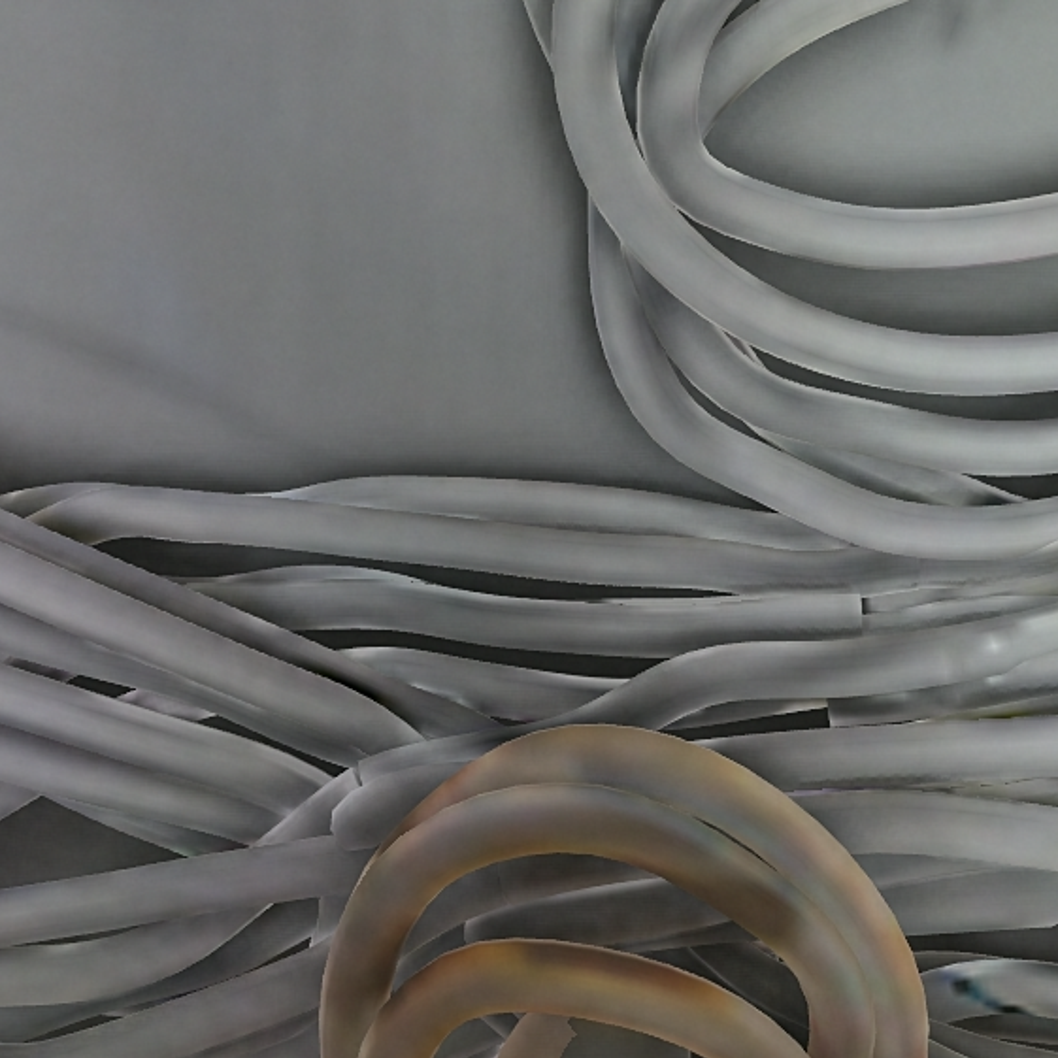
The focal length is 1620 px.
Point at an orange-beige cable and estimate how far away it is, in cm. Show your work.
Position in the image: (462, 821)
Endpoints: (345, 905), (888, 905)
Size in the image = 888 − 345 = 543 px
True size ≈ 2.7 cm
Distance from the camera = focal length × true size / size in the image = 1620 × 2.7 / 543 = 8.1 cm
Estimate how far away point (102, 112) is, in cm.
10.9
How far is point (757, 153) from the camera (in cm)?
10.7
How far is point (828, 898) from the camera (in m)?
0.080
